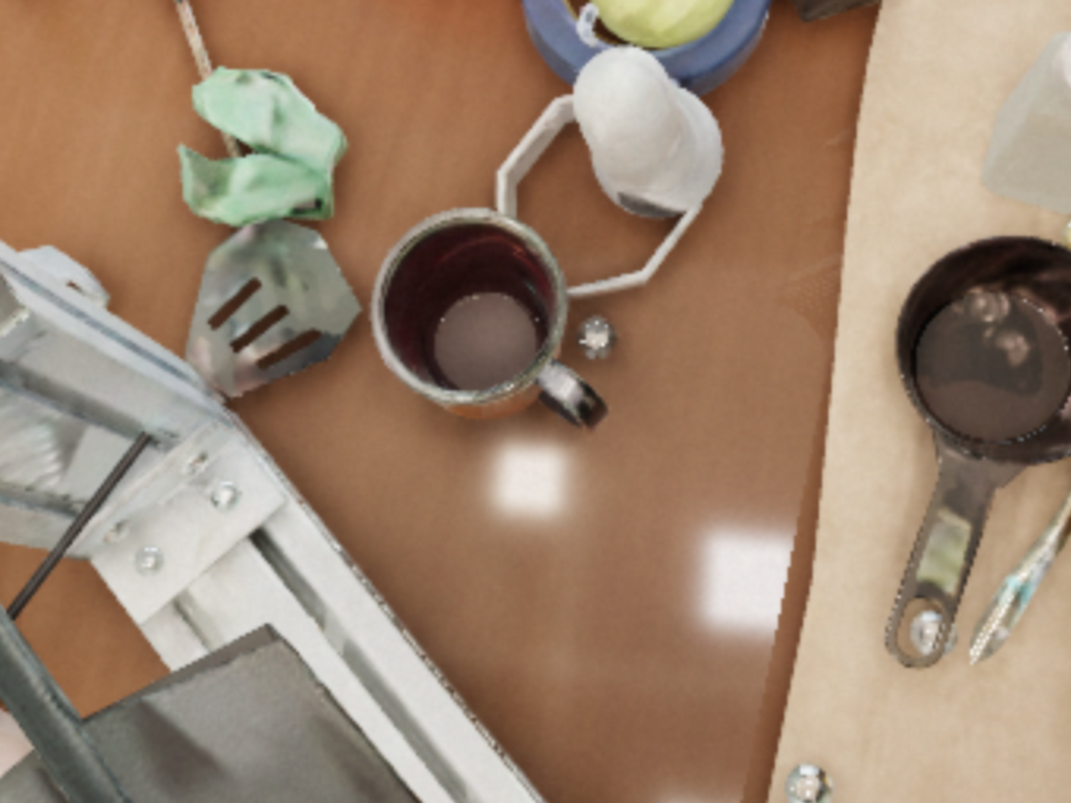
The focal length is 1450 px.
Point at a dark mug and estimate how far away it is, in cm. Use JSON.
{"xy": [442, 329], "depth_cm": 63.1}
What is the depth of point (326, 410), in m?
0.63
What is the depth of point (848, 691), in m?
0.58
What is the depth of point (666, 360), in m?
0.62
